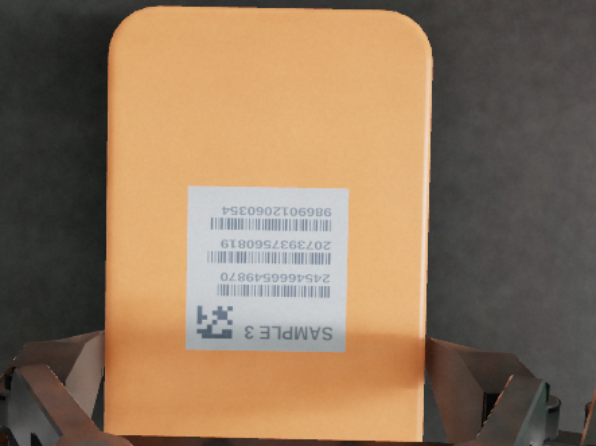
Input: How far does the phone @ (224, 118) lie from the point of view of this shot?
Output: 0.221 m.
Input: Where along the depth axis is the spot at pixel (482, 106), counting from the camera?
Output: 0.265 m.
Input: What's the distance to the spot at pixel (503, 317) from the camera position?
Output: 0.268 m.
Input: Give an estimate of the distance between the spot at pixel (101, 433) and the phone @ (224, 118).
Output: 0.109 m.
